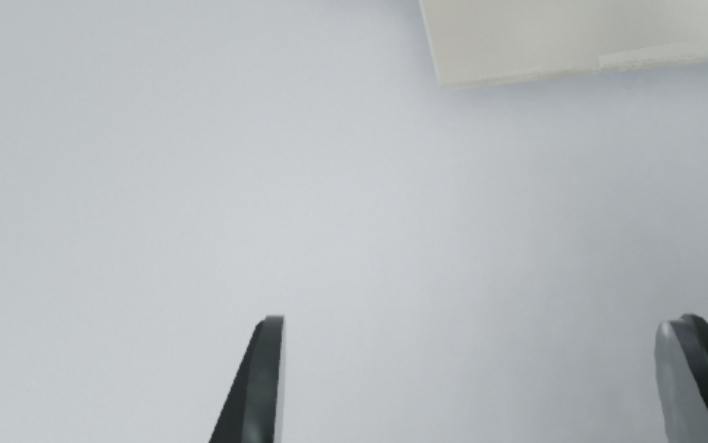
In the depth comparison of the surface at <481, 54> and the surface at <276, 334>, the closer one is the surface at <276, 334>.
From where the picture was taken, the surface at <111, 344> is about 8 inches away.
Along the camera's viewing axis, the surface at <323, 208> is 8 inches out.
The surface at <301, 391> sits 8 inches from the camera.
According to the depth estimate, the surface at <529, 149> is 8 inches from the camera.
